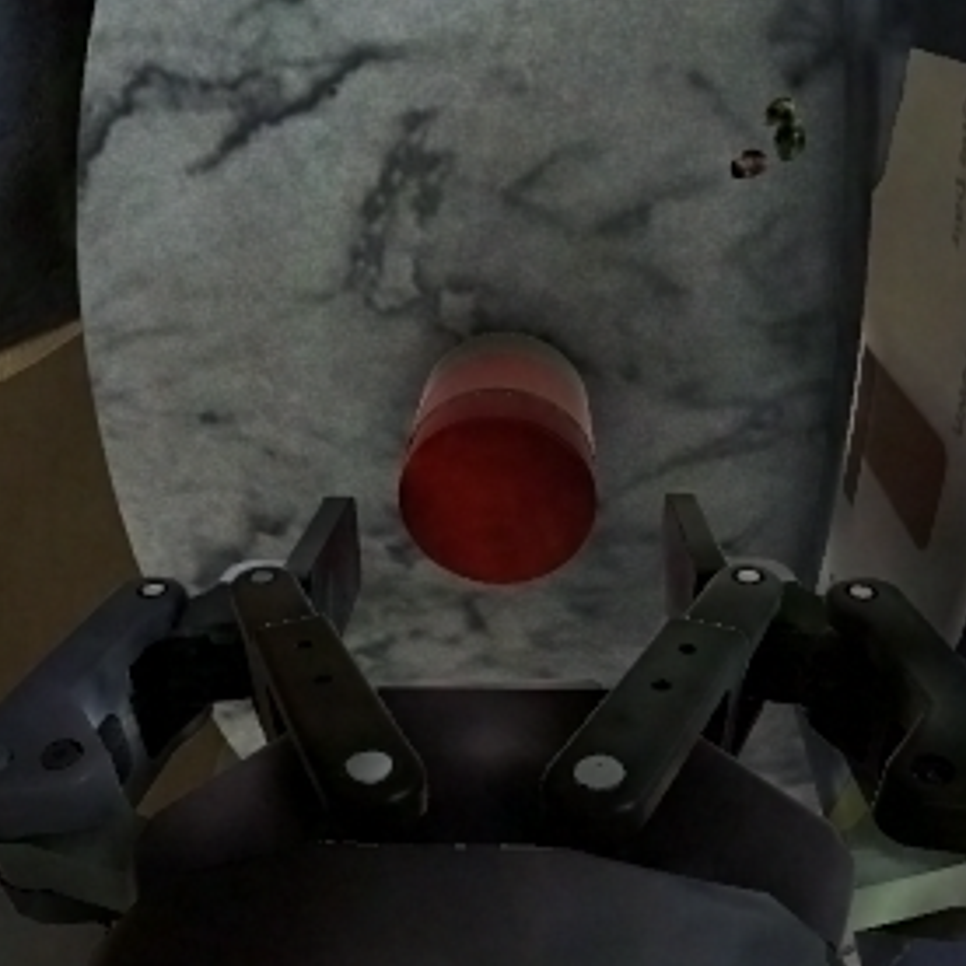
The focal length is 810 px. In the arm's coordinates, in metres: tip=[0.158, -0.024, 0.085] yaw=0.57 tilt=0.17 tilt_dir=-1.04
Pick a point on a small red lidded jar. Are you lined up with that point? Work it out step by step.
Small red lidded jar: at (526, 365)
Spot straight below the gripper: (517, 430)
Error right in the image ~ 0.004 m
Error up in the image ~ 0.030 m
Image right, in the arm's axes = (cos(yaw), sin(yaw)) = (cos(0.57), sin(0.57)) = (0.842, 0.540)
Image up, in the arm's axes = (-sin(yaw), cos(yaw)) = (-0.540, 0.842)
Move = error right * image right + error up * image up = 0.004 * (0.842, 0.540) + 0.030 * (-0.540, 0.842) = (-0.013, 0.027) m
Target = tip + move = (0.158, -0.024) + (-0.013, 0.027) = (0.145, 0.003) m
Length of the move = sqrt((-0.013)**2 + 0.027**2) = 0.030 m
Lined up (within 0.02 m)? 0.030 >= 0.02, so no
